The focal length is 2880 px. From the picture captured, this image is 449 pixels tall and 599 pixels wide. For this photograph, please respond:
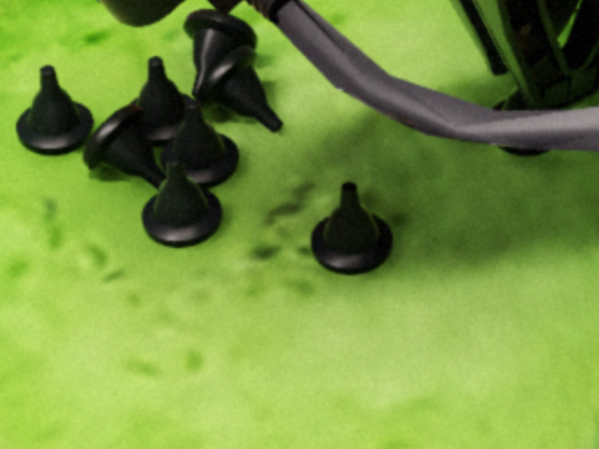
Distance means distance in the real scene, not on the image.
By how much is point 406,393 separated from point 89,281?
0.07 m

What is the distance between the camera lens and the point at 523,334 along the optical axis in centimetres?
53.4

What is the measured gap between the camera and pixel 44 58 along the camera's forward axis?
0.60 m

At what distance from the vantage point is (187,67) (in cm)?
59.5

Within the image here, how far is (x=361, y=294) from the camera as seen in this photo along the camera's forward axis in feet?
1.78

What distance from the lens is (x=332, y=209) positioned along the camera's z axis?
0.56m

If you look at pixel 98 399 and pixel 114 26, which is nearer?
pixel 98 399

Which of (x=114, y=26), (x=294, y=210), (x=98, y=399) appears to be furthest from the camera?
(x=114, y=26)

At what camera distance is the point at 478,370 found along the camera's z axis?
0.53 m

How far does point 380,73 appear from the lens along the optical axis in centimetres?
44.2

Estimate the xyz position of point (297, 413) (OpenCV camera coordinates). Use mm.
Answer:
(0, 34, 522)

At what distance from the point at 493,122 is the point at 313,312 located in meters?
0.12

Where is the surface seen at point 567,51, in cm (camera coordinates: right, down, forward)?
(5.2, -3.3, 56.0)

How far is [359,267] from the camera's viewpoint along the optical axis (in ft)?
1.79

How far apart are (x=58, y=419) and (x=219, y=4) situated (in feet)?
0.32

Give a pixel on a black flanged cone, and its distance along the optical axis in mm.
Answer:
[47, 118], 574 mm

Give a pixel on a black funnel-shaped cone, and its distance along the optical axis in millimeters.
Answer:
(342, 239), 545 millimeters

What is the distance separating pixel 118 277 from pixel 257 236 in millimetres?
29
